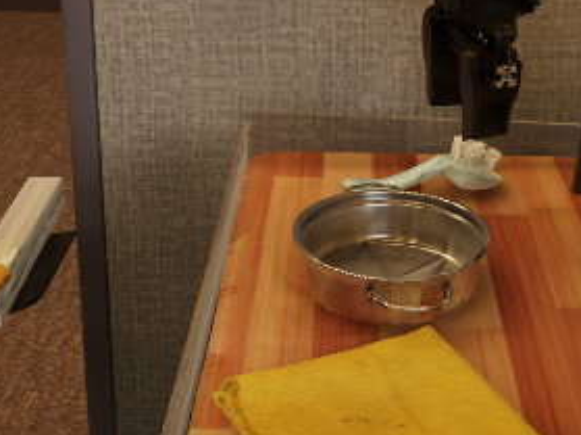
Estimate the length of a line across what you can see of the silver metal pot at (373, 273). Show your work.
Actual span ≈ 9.2 cm
Edge pixels: (291, 232), (476, 278)
Span in the image = √((476 − 291)² + (278 − 232)²) = 191 px
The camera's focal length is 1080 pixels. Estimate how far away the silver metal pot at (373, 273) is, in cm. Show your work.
Distance from the camera = focal length × actual span / span in the image = 1080 × 9.2 / 191 = 52.0 cm
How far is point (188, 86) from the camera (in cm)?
70.7
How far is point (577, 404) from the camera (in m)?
0.455
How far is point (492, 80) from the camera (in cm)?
54.2
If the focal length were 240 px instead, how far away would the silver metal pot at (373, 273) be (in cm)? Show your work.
Distance from the camera = focal length × actual span / span in the image = 240 × 9.2 / 191 = 11.6 cm
